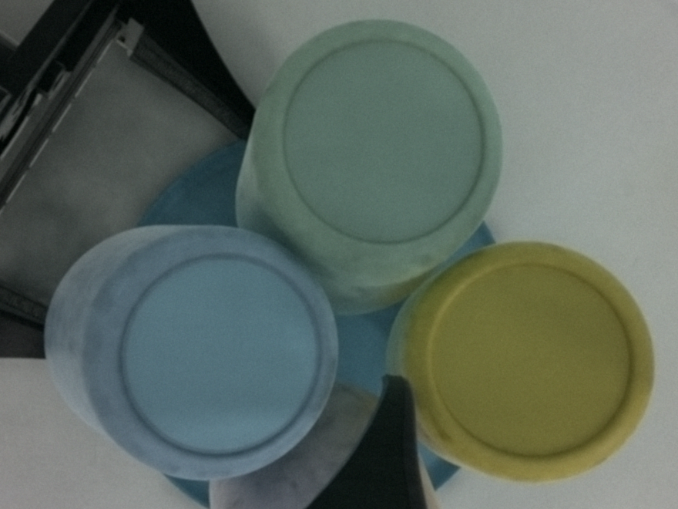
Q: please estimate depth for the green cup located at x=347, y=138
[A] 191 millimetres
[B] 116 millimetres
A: [B] 116 millimetres
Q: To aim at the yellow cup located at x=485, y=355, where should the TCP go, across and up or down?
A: 20 millimetres left, 4 millimetres up
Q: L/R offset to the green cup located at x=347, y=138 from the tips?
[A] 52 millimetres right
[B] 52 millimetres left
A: [B] 52 millimetres left
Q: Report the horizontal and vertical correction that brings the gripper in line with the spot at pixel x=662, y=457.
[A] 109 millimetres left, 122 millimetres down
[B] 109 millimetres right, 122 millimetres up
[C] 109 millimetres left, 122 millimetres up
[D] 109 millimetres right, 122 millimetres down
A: [D] 109 millimetres right, 122 millimetres down
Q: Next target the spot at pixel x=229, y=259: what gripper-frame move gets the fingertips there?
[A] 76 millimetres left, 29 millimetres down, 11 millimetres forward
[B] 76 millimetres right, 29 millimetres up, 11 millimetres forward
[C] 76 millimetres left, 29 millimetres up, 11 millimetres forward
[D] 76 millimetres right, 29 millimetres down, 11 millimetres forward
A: [C] 76 millimetres left, 29 millimetres up, 11 millimetres forward
